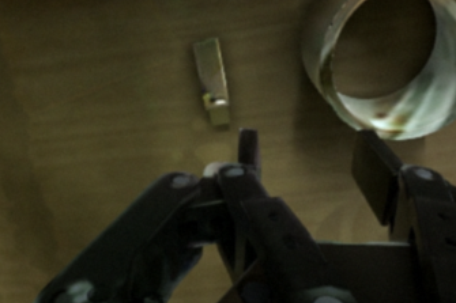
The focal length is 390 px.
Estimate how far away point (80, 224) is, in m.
0.290
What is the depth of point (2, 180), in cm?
27.7
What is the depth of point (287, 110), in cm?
25.9
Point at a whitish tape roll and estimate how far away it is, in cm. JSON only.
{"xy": [455, 7], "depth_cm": 20.9}
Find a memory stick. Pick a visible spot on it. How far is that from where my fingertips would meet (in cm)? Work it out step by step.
Where the fingertips would meet: pixel (302, 147), depth ≈ 16.9 cm
Memory stick: pixel (213, 91), depth ≈ 24.6 cm
Ahead = object depth - fingertip depth = 24.6 - 16.9 = 7.7 cm
Right of the fingertips ≈ -4.0 cm
Down from the fingertips ≈ -2.7 cm
Straight-line distance = sqrt(ahead^2 + right^2 + down^2) = sqrt(7.7^2 + (-4.0)^2 + (-2.7)^2) = 9.1 cm
